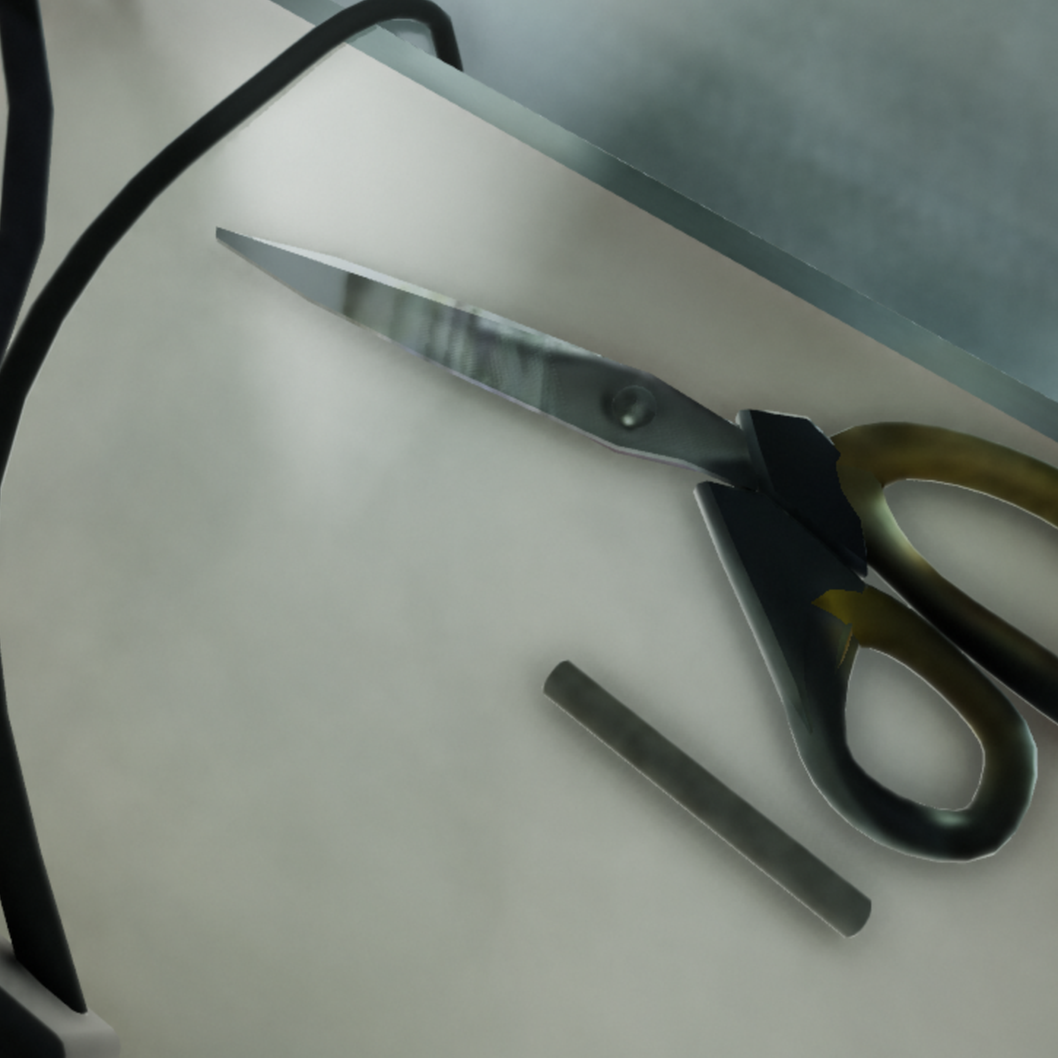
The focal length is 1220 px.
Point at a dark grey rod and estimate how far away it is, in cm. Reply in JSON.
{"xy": [794, 861], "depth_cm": 19.0}
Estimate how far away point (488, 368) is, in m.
0.226
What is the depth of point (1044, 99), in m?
0.219
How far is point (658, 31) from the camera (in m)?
0.264
